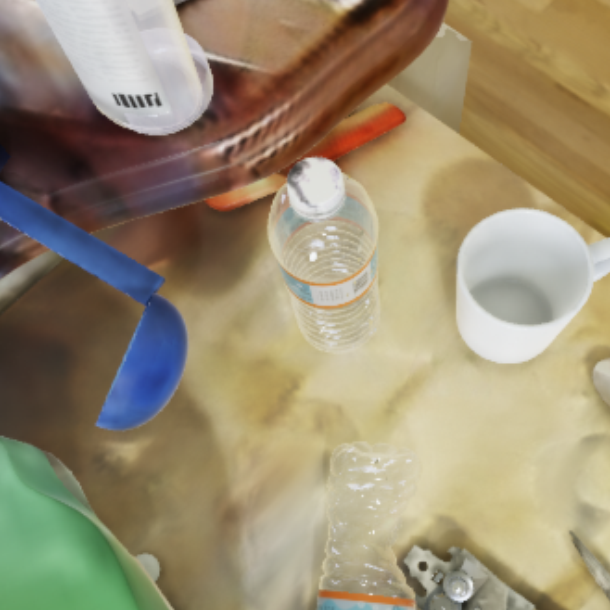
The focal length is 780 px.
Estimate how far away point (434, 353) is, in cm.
56.8
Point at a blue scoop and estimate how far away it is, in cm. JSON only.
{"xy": [151, 366], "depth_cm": 39.3}
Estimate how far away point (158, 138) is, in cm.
46.7
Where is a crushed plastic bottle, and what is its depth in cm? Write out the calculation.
Position in the image: (360, 518)
Edge pixels: (317, 600), (415, 605)
Size in the image = √((415 - 317)² + (605 - 600)²) = 98 px
True size ≈ 5.9 cm
Distance = focal length × true size / size in the image = 780 × 5.9 / 98 = 47.0 cm
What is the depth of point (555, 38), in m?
1.736
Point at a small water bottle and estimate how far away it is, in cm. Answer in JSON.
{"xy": [308, 256], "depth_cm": 41.8}
